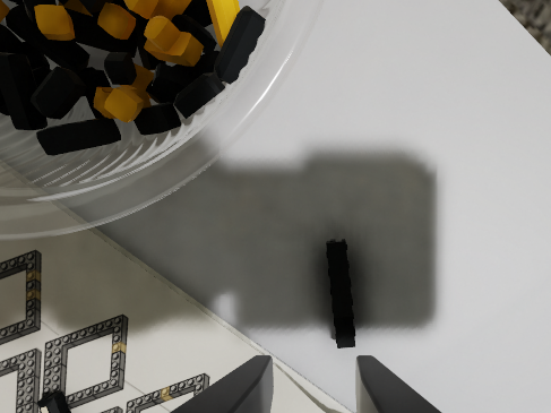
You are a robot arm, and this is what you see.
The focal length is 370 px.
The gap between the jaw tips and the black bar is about 46 millimetres.
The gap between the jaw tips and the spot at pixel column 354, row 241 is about 62 millimetres.
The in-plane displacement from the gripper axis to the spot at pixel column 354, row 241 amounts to 13 millimetres to the right and 22 millimetres up.
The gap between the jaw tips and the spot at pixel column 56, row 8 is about 126 millimetres.
